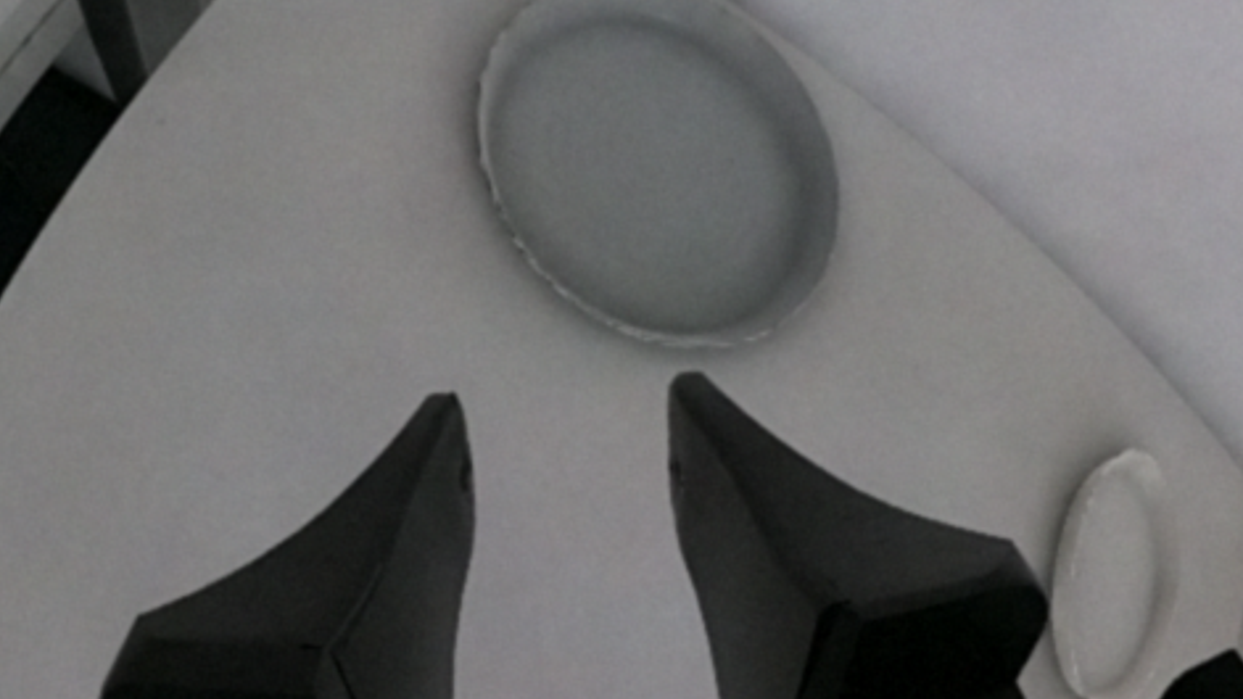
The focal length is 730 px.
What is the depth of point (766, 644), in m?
0.065
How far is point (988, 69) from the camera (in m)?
0.336
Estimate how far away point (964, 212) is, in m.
0.408
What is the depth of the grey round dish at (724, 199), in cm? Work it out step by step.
True size: about 18.7 cm
Opposite edges: (514, 18), (801, 305)
Apparent size = sqrt((801 - 514)^2 + (305 - 18)^2) = 406 px
Distance = focal length * true size / apparent size = 730 * 18.7 / 406 = 33.6 cm
